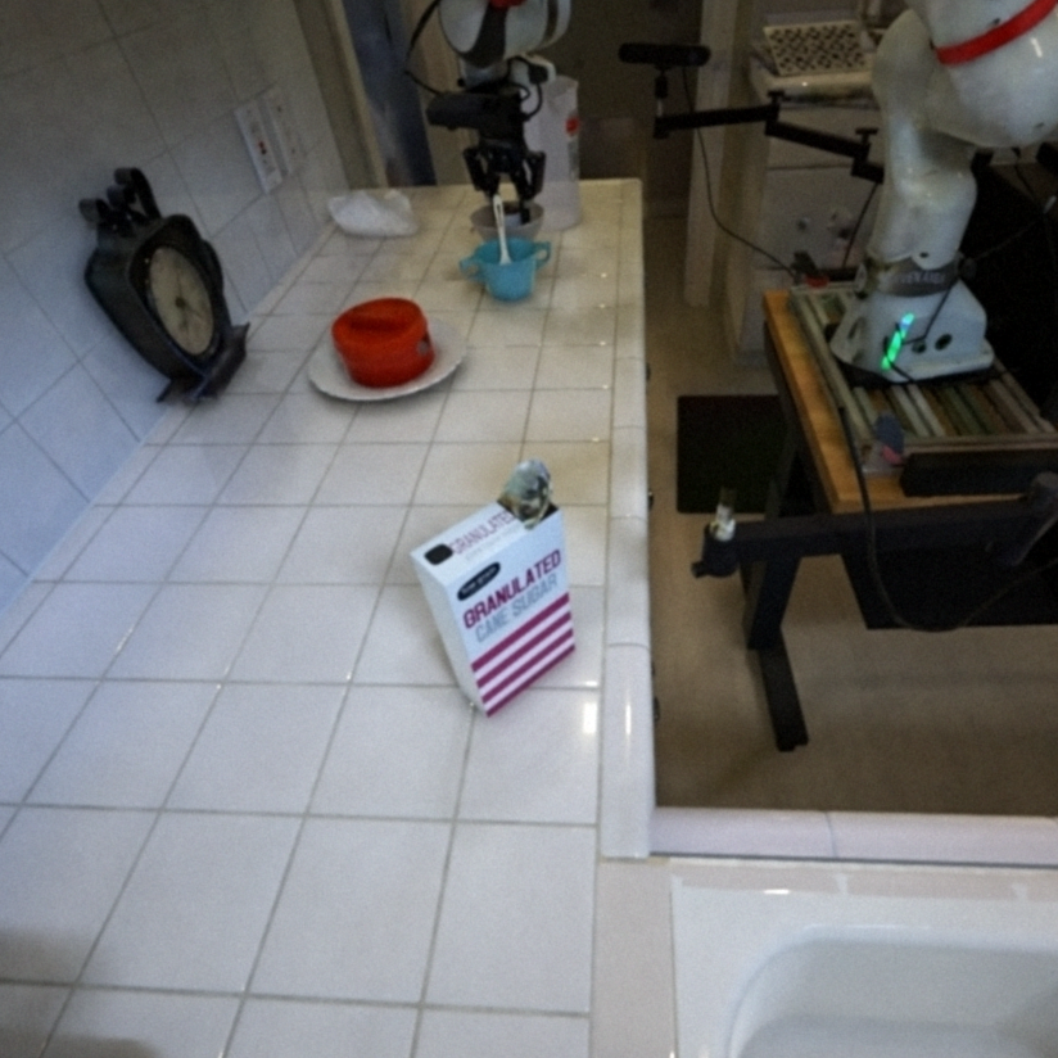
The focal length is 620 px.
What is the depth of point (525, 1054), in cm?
35.9
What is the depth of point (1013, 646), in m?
1.609
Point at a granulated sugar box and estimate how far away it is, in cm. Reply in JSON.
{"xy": [510, 548], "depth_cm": 39.8}
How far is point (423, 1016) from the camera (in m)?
0.374
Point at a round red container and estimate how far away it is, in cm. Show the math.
Location: (384, 325)
Opposite edges: (340, 354), (428, 331)
Apparent size = √((428 − 340)² + (354 − 331)²) = 91 px
Physical size ≈ 11.5 cm
Distance from the camera = focal length × physical size ÷ apparent size = 620 × 11.5 ÷ 91 = 78.4 cm
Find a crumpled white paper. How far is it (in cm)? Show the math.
Location: (348, 212)
Opposite edges: (331, 212), (413, 212)
Apparent size = 413 − 331 = 82 px
Physical size ≈ 14.9 cm
Distance from the camera = focal length × physical size ÷ apparent size = 620 × 14.9 ÷ 82 = 112.7 cm
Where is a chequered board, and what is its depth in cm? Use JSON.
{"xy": [819, 40], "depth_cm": 187.7}
